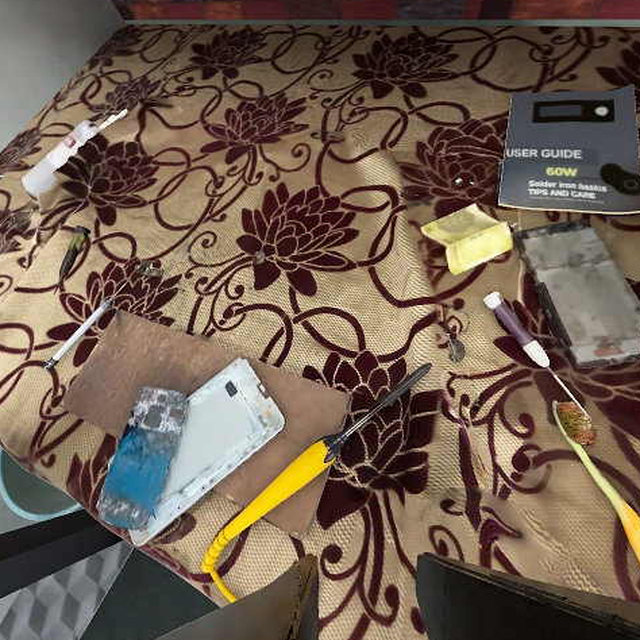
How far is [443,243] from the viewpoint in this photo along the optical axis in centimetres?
29.5

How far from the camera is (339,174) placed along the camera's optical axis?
1.193ft

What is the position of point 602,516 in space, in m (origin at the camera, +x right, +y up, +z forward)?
(0.208, -0.144, 0.205)

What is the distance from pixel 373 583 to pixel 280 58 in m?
0.727

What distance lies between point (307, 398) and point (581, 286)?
0.275 meters

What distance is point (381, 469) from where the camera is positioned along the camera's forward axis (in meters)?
0.242

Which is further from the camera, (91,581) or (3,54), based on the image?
(91,581)

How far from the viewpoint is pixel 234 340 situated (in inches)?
12.20

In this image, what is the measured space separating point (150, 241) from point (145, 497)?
0.311 metres

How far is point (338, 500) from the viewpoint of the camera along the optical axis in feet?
0.786

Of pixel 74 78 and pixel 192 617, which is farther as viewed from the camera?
pixel 74 78

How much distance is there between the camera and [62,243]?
15.65 inches

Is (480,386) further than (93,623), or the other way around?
(93,623)

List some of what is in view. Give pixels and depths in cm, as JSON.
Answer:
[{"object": "yellow soldering iron", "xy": [315, 459], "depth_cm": 21.7}, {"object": "yellow folded paper", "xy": [471, 236], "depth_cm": 29.2}, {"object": "grey user guide", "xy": [574, 168], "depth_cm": 30.1}, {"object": "blue rectangular panel", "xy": [151, 408], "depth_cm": 26.7}, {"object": "brown wooden board", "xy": [95, 396], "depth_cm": 29.5}]

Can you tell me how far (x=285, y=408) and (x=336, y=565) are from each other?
124 millimetres

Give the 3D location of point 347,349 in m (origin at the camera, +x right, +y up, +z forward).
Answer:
(0.028, -0.029, 0.283)

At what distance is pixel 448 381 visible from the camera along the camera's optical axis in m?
0.252

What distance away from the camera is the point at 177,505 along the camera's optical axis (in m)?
0.237
